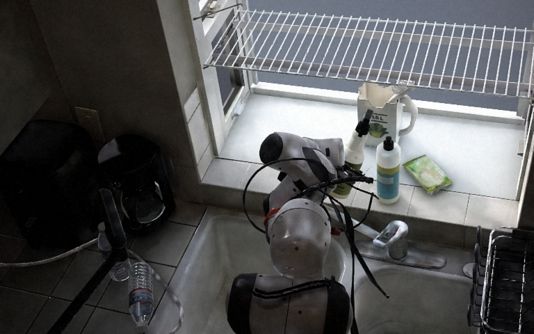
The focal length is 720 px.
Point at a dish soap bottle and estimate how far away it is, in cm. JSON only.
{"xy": [389, 190], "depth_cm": 188.9}
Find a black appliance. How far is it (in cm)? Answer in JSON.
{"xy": [127, 166], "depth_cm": 188.9}
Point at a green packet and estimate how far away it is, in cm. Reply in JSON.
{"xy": [419, 167], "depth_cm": 198.3}
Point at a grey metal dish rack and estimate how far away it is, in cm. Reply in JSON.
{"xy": [517, 244], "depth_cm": 181.2}
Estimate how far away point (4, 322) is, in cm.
188.5
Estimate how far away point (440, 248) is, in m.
1.91
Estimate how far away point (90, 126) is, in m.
2.03
